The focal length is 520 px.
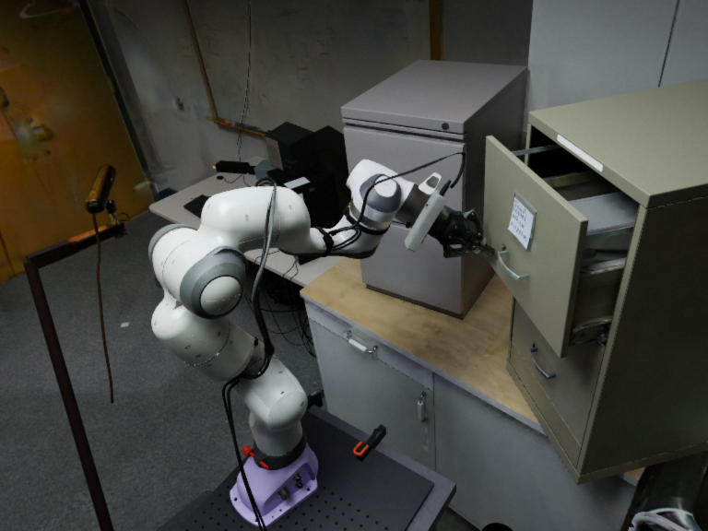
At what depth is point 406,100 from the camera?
148.3cm

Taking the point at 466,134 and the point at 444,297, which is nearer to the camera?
the point at 466,134

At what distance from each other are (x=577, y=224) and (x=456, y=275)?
79.3cm

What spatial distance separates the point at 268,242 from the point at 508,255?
55.1 cm

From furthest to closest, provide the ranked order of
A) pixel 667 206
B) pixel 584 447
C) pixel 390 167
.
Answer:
1. pixel 390 167
2. pixel 584 447
3. pixel 667 206

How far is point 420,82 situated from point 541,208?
0.825 meters

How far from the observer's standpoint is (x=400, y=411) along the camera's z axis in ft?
6.265

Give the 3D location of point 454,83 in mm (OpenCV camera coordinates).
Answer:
(296, -539, 1554)

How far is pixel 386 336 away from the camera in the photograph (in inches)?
66.83

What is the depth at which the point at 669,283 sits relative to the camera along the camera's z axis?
0.899 meters

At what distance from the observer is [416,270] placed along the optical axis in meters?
1.689

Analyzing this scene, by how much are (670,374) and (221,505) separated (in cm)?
103.1

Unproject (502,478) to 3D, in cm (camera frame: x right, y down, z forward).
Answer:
(47.2, 67.6, 166.3)

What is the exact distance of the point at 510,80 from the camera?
4.990 ft

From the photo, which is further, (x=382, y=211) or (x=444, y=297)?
(x=444, y=297)

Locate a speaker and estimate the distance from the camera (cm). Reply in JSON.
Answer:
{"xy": [284, 155], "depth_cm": 218.8}

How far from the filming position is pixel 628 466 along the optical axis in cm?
123.2

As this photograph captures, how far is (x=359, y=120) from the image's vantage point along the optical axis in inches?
58.75
